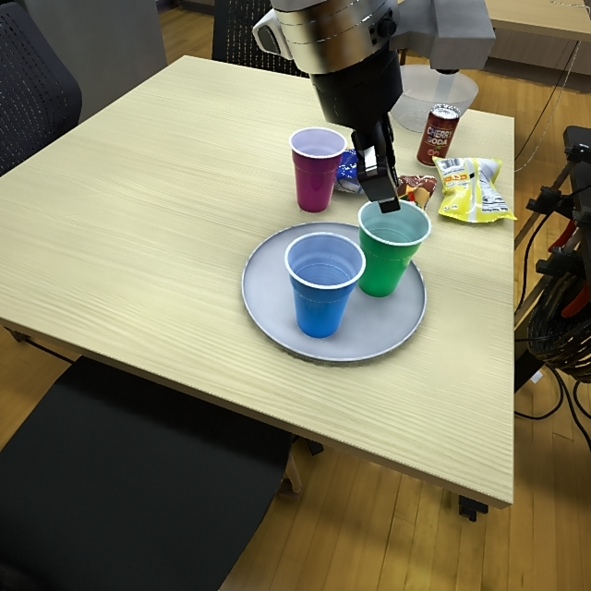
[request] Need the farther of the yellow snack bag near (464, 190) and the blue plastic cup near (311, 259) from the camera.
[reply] yellow snack bag
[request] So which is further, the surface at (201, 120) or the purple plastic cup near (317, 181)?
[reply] surface at (201, 120)
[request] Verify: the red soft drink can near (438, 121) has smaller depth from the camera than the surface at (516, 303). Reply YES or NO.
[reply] YES
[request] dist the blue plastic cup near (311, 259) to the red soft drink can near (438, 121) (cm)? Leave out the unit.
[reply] 43.3
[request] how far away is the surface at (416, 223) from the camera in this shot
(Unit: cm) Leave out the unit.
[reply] 52.6
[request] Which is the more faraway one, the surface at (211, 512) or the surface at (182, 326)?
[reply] surface at (211, 512)
